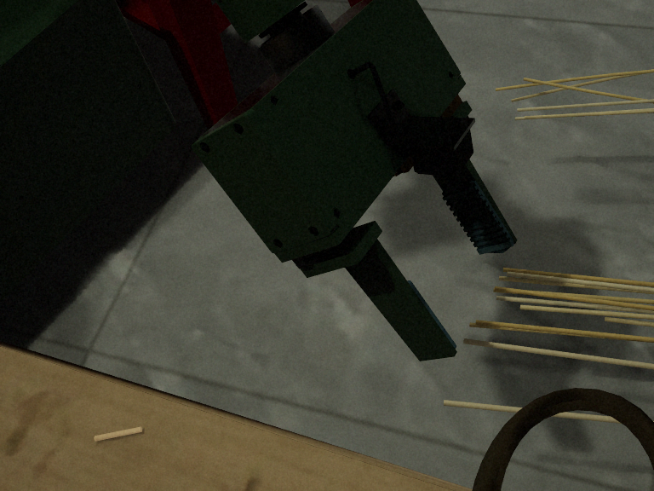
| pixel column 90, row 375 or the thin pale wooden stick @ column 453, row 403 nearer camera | Pixel column 90, row 375. |
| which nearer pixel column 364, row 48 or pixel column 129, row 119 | Pixel column 364, row 48. |
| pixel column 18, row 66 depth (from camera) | 24.0 inches. |
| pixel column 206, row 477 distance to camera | 7.9 inches. |
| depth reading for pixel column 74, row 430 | 8.5 inches. |
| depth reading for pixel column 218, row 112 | 31.7 inches. |
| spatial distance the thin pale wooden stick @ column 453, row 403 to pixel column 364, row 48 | 8.6 inches. |
